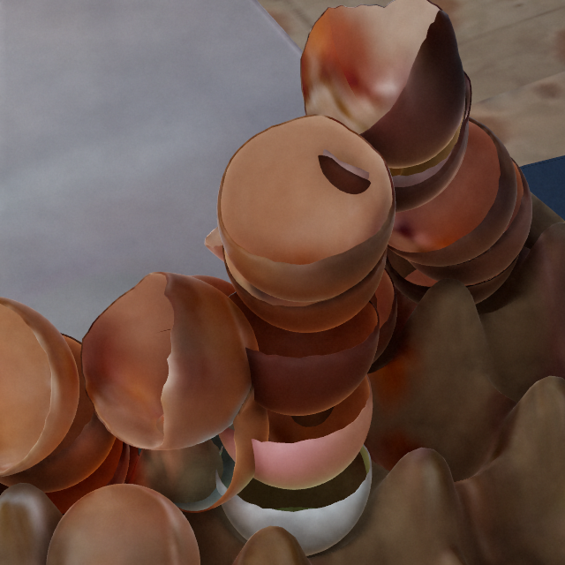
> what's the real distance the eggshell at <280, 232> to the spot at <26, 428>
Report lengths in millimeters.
Approx. 90 mm.
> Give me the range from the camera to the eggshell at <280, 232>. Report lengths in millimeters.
Approx. 427 mm.
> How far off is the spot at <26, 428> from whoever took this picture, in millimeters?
Approx. 431 mm.
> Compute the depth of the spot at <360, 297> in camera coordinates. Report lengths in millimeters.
Approx. 407 mm.
